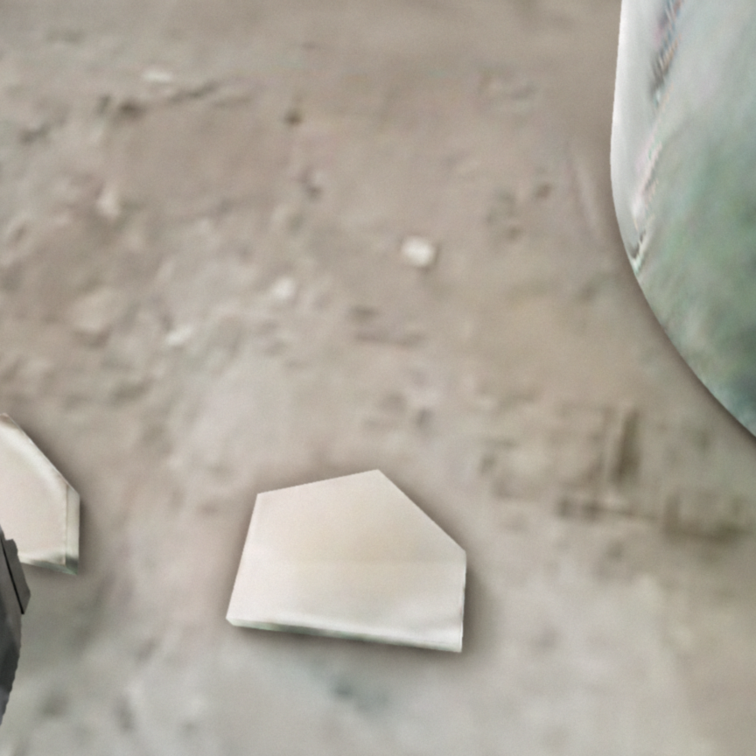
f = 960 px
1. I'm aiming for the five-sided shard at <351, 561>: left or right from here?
left
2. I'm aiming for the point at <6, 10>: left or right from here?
left
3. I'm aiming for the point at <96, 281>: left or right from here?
left
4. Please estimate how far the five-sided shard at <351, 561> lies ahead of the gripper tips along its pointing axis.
approximately 9.9 centimetres
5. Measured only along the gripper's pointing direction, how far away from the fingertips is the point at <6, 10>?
approximately 28.0 centimetres
